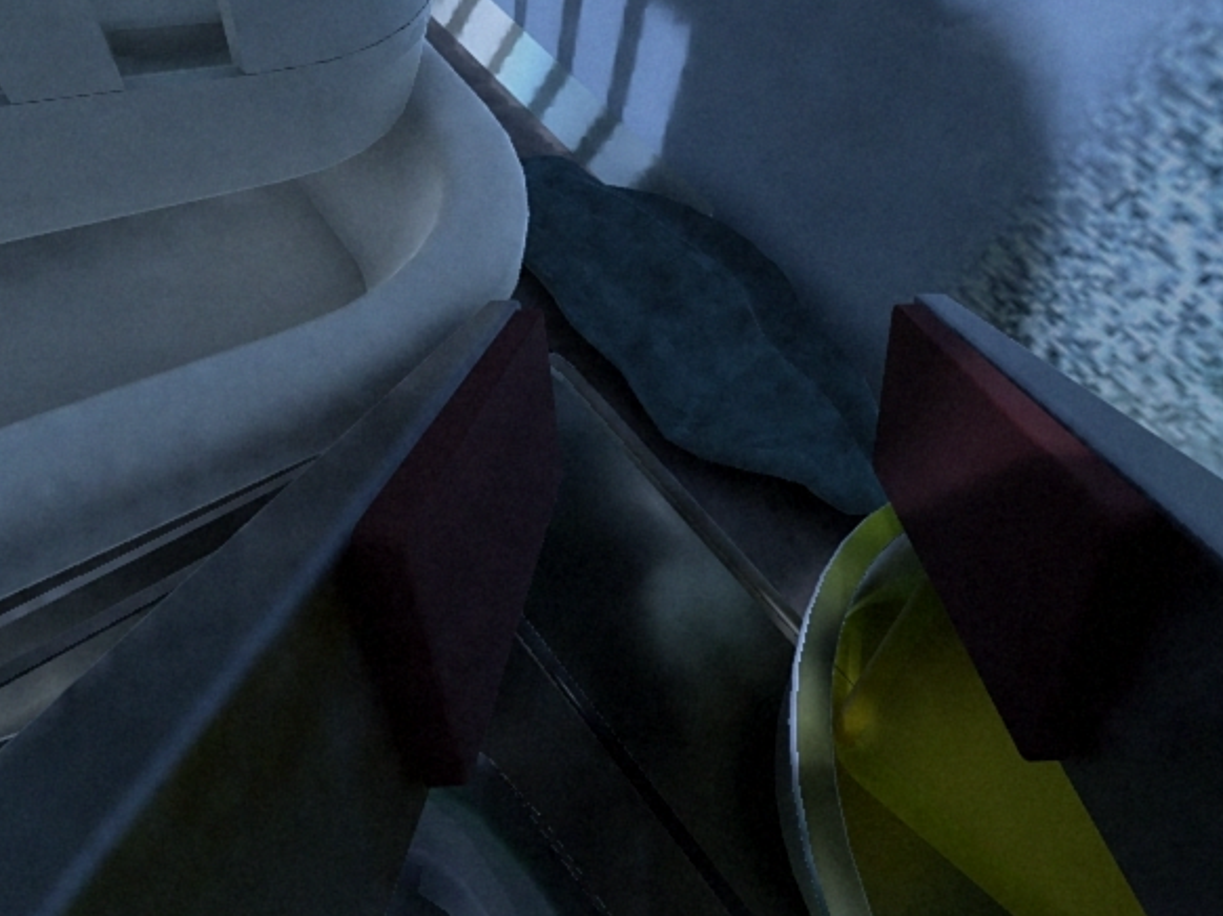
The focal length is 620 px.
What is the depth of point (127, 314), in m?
0.085
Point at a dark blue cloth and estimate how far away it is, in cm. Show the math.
Location: (686, 278)
Endpoints: (557, 155), (857, 514)
Span in the image = √((857 - 557)² + (514 - 155)²) = 468 px
Physical span ≈ 11.4 cm
Distance from the camera = focal length × physical span / span in the image = 620 × 11.4 / 468 = 15.1 cm
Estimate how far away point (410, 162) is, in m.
0.091
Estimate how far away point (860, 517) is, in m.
0.139
